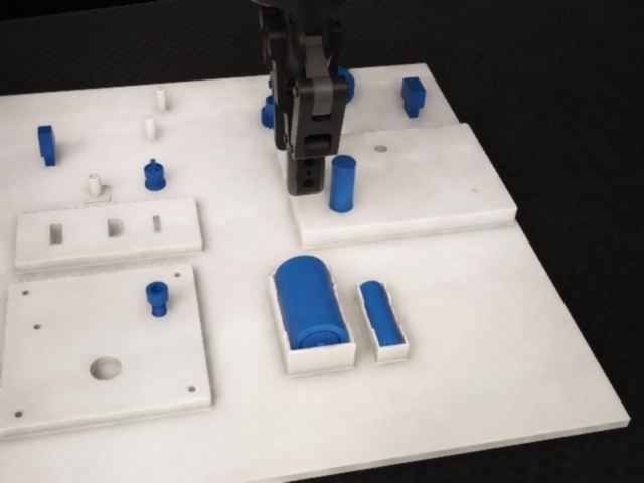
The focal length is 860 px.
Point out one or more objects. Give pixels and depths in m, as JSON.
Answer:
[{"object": "blue block", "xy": [412, 106], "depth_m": 0.673}, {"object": "thin blue cylinder", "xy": [376, 313], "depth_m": 0.504}, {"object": "large blue cylinder", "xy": [303, 315], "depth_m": 0.477}, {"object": "small blue cylinder", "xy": [158, 290], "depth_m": 0.499}]

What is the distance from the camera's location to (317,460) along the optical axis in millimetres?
444

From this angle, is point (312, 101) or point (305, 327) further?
point (305, 327)

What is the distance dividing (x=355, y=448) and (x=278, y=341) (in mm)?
84

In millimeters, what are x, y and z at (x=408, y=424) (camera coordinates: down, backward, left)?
(99, -464, -47)

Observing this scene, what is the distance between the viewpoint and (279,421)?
1.514 ft

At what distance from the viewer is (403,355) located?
0.49m

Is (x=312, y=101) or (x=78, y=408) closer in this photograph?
(x=312, y=101)

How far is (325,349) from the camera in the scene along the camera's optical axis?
18.70 inches

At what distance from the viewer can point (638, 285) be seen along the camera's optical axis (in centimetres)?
56.0

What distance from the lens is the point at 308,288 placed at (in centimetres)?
49.0

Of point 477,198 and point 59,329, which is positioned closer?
point 59,329

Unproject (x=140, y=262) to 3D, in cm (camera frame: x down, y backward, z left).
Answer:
(1.3, -54.8, 11.6)

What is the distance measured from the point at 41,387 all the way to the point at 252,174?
22.7 cm

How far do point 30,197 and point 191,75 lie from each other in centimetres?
19.9

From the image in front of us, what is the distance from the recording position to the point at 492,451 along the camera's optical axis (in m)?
0.46

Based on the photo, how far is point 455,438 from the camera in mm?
458

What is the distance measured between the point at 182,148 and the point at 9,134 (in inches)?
5.18
